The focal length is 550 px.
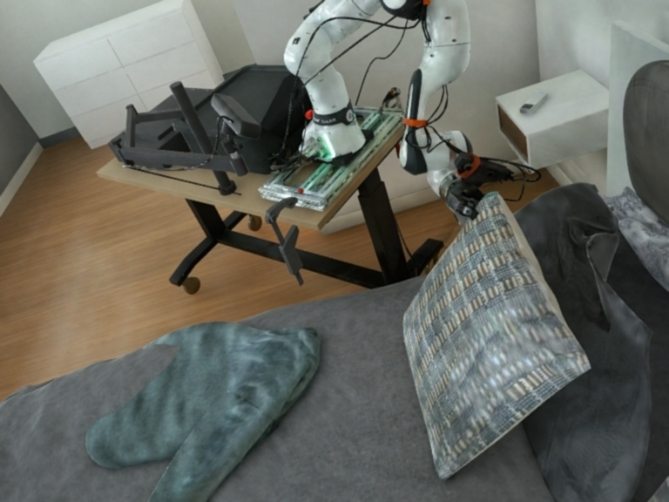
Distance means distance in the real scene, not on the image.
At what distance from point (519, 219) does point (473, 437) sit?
594 mm

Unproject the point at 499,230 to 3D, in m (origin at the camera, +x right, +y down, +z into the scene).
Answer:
(0.350, -0.043, 1.163)

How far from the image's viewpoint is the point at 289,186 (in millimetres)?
1752

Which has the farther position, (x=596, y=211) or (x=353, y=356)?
(x=353, y=356)

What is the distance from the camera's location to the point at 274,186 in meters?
1.70

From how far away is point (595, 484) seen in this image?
98.8cm

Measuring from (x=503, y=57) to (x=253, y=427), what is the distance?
1.81 meters

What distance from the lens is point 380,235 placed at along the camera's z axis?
6.181 ft

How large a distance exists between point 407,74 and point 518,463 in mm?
1658

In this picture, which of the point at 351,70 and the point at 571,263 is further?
the point at 351,70

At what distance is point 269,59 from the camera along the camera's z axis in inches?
86.18

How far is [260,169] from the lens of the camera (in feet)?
6.02

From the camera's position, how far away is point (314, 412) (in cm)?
140.6

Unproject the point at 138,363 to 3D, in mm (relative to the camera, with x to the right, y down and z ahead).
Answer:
(-582, 336, 1631)

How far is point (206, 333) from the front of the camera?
166.6cm

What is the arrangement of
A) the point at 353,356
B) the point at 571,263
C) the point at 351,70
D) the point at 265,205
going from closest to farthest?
the point at 571,263 → the point at 353,356 → the point at 265,205 → the point at 351,70

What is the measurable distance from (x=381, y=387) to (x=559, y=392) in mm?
449
